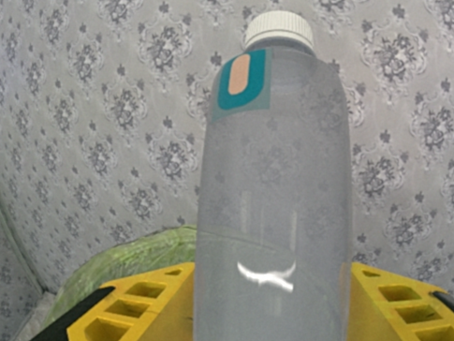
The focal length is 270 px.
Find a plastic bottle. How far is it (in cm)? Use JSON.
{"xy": [294, 307], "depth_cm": 6.4}
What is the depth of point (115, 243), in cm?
38.9
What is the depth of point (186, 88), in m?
0.253
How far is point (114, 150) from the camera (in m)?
0.303
